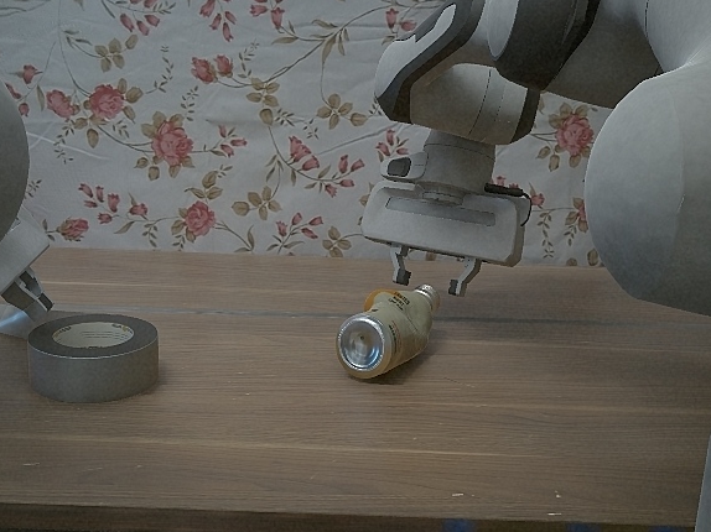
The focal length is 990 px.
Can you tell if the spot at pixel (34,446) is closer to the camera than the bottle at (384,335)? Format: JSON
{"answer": true}
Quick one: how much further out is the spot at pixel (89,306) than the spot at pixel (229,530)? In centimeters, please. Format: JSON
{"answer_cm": 44.3}
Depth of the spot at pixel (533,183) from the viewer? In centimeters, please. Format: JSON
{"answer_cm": 150.2}
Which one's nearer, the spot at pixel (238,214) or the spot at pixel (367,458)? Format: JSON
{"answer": "spot at pixel (367,458)"}
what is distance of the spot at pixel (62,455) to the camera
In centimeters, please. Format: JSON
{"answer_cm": 86.7}
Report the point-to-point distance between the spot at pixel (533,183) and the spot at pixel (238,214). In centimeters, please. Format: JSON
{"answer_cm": 45.0}
